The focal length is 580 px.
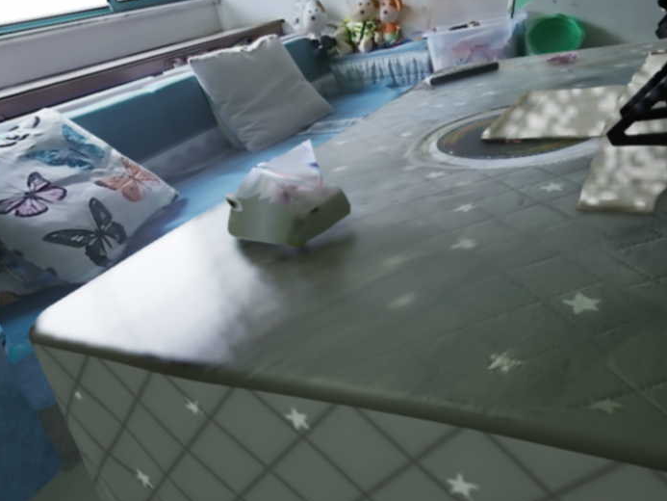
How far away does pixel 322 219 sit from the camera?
609 millimetres

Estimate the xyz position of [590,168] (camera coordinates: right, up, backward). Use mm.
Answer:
(278, 89, -618)

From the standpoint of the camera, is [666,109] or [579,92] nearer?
[666,109]

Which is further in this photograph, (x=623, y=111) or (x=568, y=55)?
(x=568, y=55)

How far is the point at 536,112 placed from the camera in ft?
2.798

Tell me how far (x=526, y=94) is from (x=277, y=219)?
0.562m

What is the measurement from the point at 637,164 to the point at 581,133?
0.144 m

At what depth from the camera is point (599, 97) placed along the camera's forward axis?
0.858 meters

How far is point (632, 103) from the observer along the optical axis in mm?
589

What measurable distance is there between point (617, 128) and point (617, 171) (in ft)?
0.221

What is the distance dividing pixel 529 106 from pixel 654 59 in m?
0.288

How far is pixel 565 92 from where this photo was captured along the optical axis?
3.029 ft

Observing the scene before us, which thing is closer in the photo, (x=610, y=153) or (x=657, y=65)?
(x=610, y=153)

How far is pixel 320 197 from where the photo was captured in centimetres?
60.9

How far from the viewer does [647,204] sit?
0.511 metres

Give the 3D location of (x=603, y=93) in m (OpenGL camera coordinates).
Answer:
(0.411, 0.238, -0.866)

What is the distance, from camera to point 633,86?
2.863 ft
